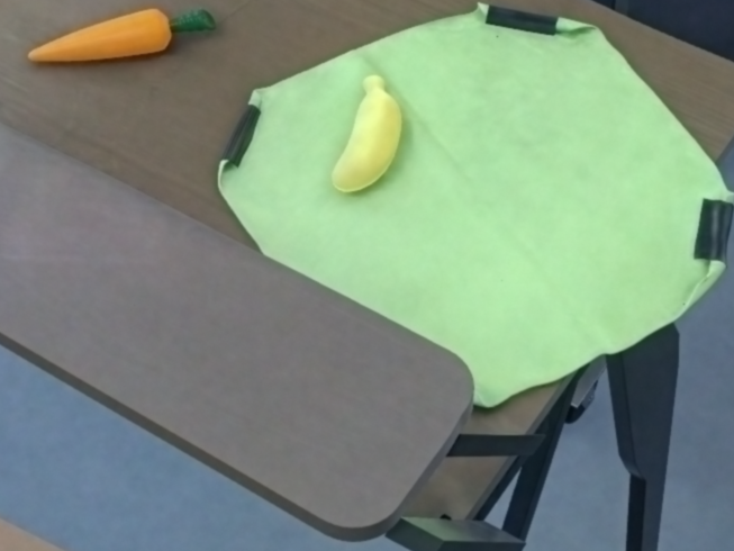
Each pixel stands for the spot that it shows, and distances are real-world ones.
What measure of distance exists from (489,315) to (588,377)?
2.492 ft

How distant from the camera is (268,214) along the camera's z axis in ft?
6.009

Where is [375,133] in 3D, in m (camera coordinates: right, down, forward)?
(0.006, -0.094, 1.836)

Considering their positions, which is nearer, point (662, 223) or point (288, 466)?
point (288, 466)

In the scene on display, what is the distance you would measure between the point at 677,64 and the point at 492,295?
238 millimetres

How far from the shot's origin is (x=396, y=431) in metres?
1.577

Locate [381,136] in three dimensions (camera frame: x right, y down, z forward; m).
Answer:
(0.010, -0.091, 1.836)

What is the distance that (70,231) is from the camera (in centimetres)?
166.4

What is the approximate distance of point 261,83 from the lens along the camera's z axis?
190.2cm

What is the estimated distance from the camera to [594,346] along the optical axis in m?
1.766

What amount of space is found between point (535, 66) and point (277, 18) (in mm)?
184

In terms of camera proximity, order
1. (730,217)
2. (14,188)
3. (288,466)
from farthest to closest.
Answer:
(730,217) > (14,188) > (288,466)

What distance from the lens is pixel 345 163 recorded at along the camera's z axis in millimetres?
1827

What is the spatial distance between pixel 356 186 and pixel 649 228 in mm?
193

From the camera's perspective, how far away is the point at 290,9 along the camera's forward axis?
1.943 meters

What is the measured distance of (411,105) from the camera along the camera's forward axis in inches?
74.32

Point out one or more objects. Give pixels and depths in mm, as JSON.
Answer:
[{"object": "yellow banana", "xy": [368, 139], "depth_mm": 1833}, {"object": "orange carrot", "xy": [116, 44], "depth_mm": 1897}]
